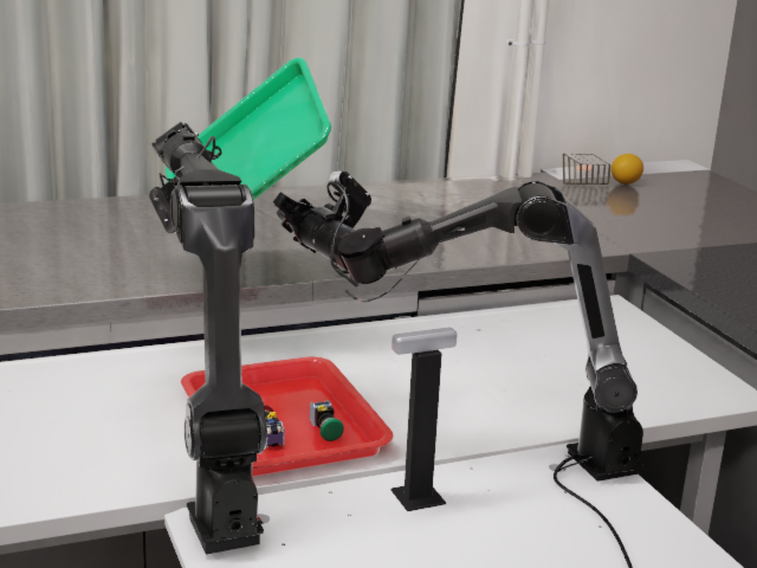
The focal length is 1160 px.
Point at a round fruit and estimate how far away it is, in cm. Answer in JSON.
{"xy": [627, 173], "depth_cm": 277.8}
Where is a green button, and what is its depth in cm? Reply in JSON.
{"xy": [331, 432], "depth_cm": 174.8}
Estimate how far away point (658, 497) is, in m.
1.663
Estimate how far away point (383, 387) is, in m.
1.940
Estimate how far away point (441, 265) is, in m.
2.225
